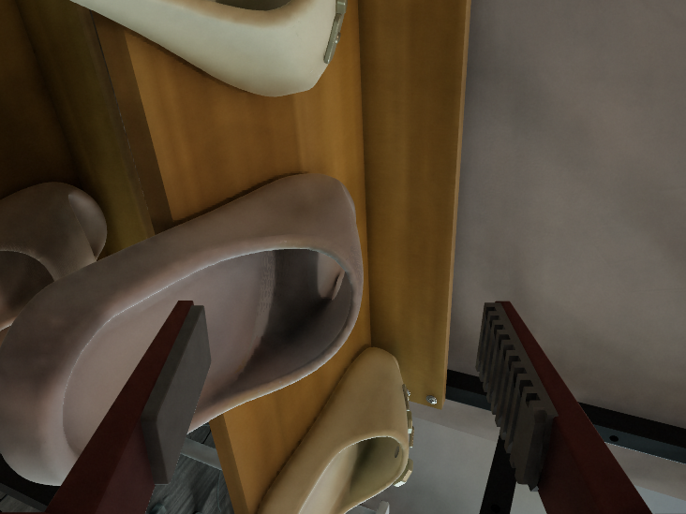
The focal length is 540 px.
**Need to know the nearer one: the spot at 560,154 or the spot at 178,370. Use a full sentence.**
Of the spot at 560,154 and the spot at 178,370, nearest the camera position is the spot at 178,370.

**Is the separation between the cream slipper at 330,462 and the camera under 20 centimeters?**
No

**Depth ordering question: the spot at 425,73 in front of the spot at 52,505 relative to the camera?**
No

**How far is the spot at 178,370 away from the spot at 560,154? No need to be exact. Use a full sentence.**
Going straight from the spot at 178,370 to the spot at 560,154 covers 42 centimeters.

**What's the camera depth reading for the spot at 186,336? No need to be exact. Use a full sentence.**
Along the camera's viewing axis, the spot at 186,336 is 12 centimeters out.

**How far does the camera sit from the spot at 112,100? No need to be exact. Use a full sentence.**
Measured from the camera, the spot at 112,100 is 58 centimeters away.

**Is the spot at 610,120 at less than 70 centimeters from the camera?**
Yes

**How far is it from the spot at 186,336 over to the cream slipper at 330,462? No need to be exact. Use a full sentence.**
distance from the spot at 186,336 to the cream slipper at 330,462 is roughly 36 centimeters

